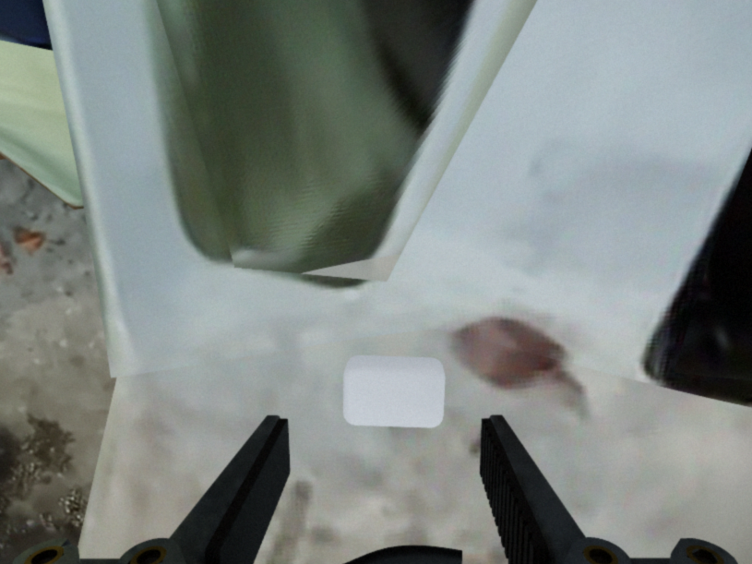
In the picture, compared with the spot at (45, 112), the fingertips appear lower.
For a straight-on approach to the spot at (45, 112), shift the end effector 29 centimeters left and 16 centimeters up.
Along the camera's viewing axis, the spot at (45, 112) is 39 centimeters out.
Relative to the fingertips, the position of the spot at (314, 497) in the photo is lower.
